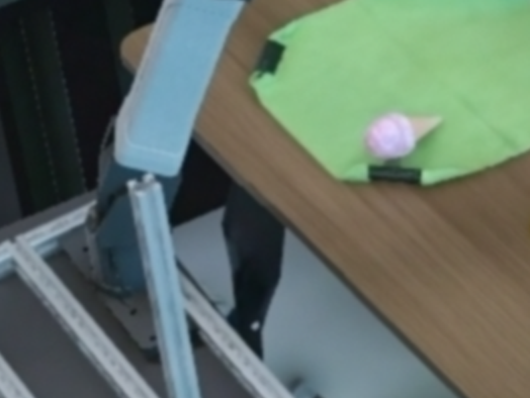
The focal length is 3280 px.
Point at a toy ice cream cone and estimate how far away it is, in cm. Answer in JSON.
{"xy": [380, 139], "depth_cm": 287.4}
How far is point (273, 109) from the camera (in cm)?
297.8
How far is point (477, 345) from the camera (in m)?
2.708
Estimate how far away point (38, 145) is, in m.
3.485
